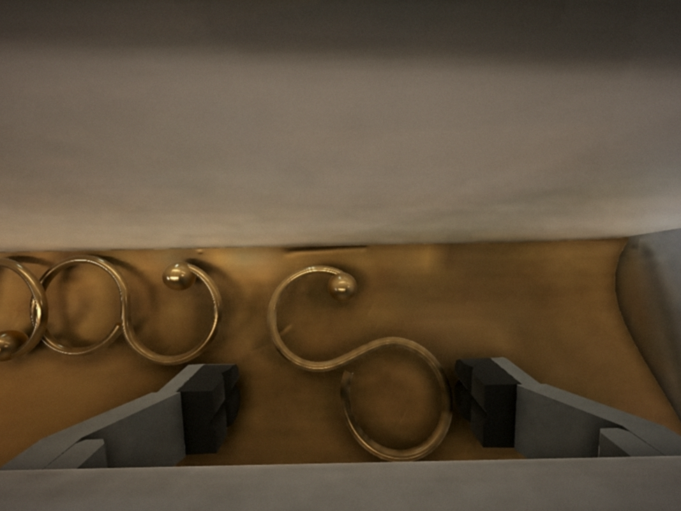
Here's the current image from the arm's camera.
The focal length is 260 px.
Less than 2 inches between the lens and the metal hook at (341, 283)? No
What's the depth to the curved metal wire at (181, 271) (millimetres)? Approximately 90 millimetres
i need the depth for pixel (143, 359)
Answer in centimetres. Approximately 9.5 centimetres
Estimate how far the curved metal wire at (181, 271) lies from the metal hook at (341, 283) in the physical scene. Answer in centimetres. Approximately 5.6 centimetres
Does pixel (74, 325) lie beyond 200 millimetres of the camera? No
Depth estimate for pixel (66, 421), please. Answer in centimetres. Approximately 8.4 centimetres
